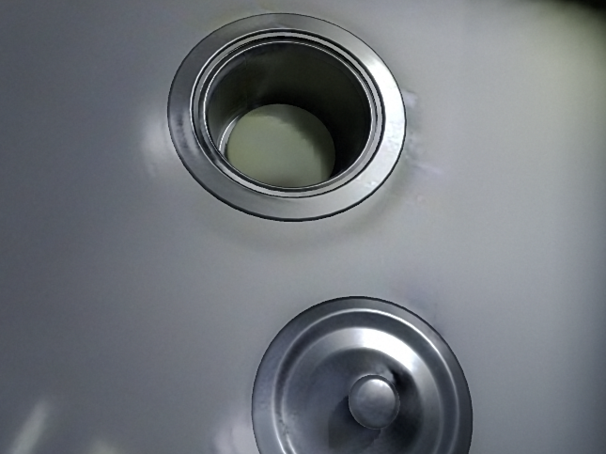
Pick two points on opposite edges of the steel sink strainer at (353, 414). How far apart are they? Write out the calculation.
Physical size ~ 7.8 cm
Edges: (250, 414), (472, 414)
Size in the image = 472 - 250 = 222 px
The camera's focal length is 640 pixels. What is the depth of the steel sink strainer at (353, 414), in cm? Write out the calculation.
Distance = focal length * physical size / size in the image = 640 * 7.8 / 222 = 22.5 cm
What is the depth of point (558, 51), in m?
0.30
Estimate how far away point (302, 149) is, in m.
0.30
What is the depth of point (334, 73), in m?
0.29
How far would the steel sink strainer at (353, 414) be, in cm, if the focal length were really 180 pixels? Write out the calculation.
Distance = focal length * physical size / size in the image = 180 * 7.8 / 222 = 6.3 cm
